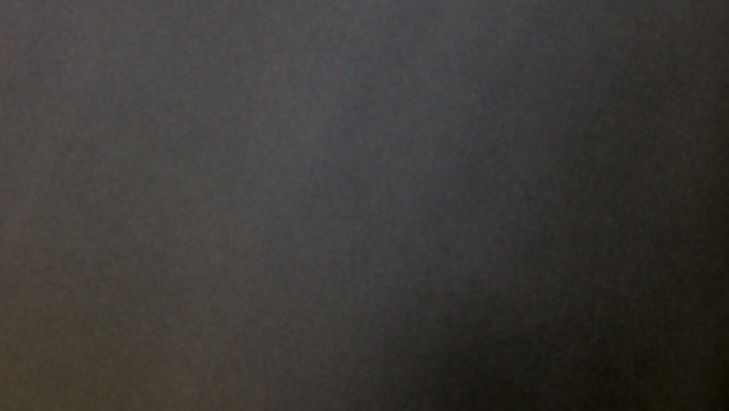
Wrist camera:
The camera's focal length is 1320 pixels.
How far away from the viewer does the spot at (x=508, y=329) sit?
Along the camera's viewing axis, the spot at (x=508, y=329) is 16.0 cm out.
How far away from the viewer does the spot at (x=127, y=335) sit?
Along the camera's viewing axis, the spot at (x=127, y=335) is 16.1 cm out.
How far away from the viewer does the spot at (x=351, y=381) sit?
Along the camera's viewing axis, the spot at (x=351, y=381) is 16.2 cm out.
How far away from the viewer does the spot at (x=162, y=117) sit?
Along the camera's viewing axis, the spot at (x=162, y=117) is 15.4 cm out.
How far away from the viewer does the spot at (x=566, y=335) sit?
Along the camera's viewing axis, the spot at (x=566, y=335) is 16.0 cm out.
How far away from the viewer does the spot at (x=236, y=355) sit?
Along the camera's viewing axis, the spot at (x=236, y=355) is 16.1 cm out.
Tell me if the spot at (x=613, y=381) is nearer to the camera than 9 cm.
no
